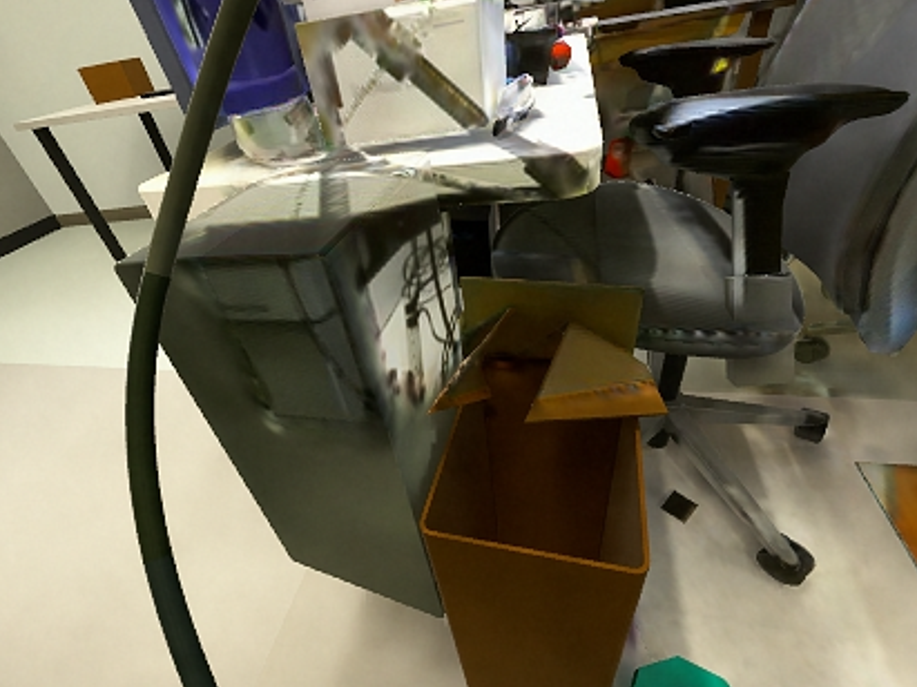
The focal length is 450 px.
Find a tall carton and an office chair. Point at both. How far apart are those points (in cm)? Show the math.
Tall carton: pixel (523, 560), depth: about 37.5 cm
Office chair: pixel (875, 197), depth: about 52.1 cm
Gap across the image: about 56.5 cm
Depth gap = 52.1 - 37.5 = 14.6 cm
Distance = sqrt(gap across the image^2 + depth gap^2) = sqrt(56.5^2 + 14.6^2) = 58.4 cm
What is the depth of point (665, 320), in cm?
66.9
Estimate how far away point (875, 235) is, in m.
0.553
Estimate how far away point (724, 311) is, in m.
0.653
